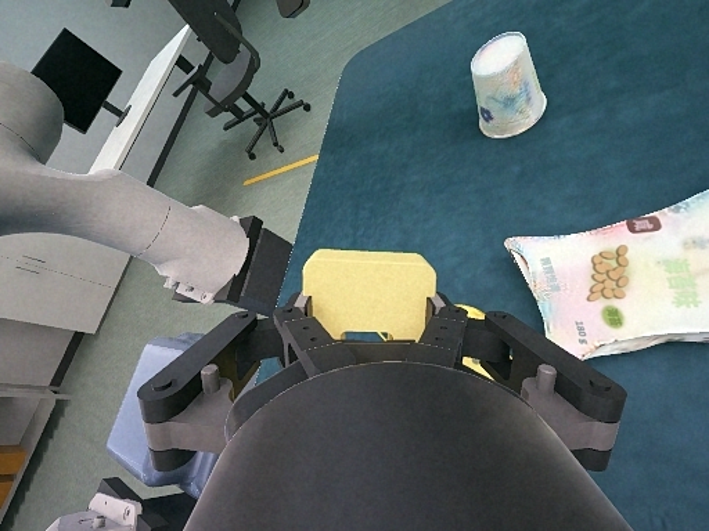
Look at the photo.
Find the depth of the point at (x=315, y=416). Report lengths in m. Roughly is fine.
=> 0.04 m
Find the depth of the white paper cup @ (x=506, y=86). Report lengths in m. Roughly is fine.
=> 0.32 m
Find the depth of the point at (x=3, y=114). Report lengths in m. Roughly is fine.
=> 0.35 m
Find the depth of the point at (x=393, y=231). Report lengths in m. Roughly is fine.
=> 0.41 m
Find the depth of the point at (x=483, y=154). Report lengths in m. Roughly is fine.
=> 0.38 m
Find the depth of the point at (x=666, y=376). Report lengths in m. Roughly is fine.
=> 0.22 m
